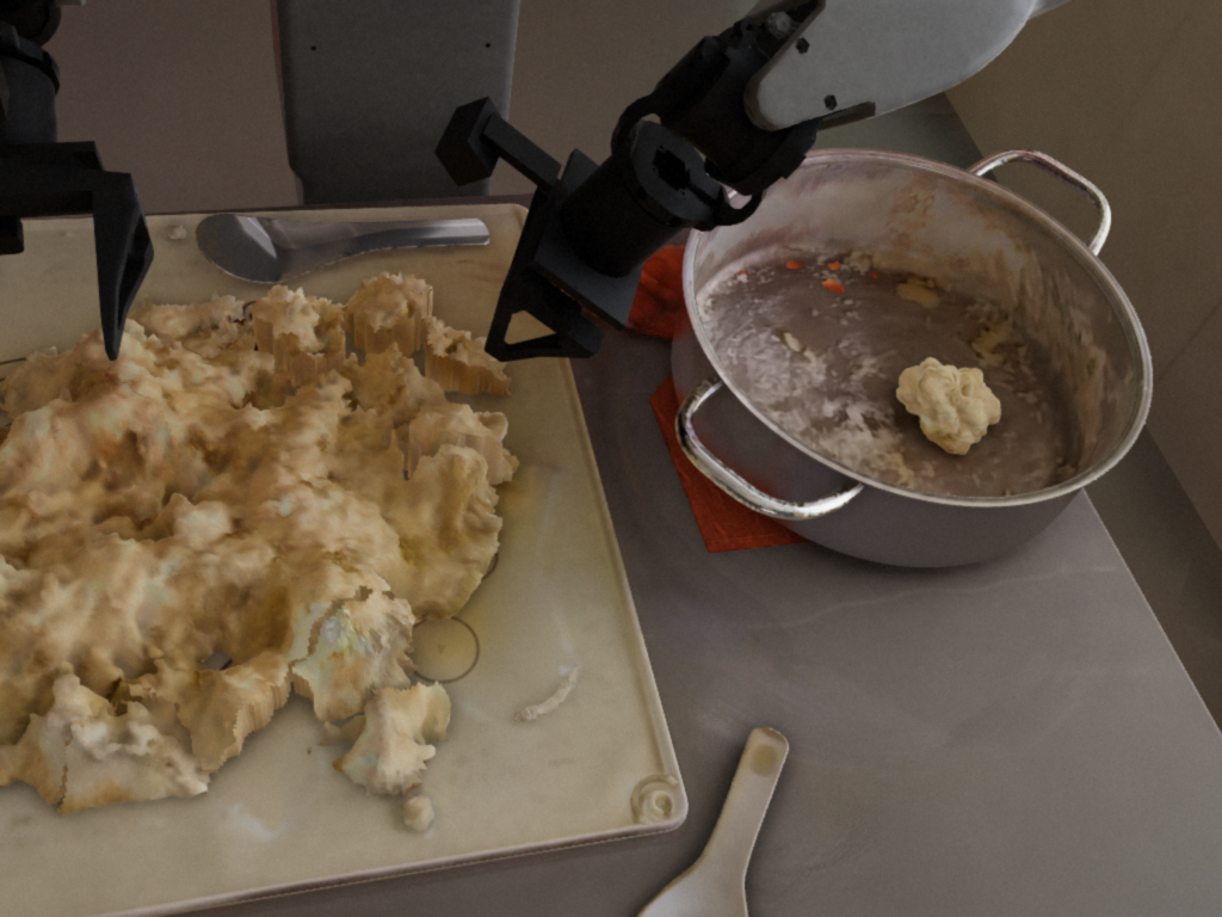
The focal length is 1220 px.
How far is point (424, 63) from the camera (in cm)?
97.1
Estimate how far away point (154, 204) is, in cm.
221.0
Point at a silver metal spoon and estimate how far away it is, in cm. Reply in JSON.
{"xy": [236, 256], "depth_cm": 85.6}
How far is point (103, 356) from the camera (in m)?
0.74
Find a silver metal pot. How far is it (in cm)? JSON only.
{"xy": [783, 383], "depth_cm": 87.9}
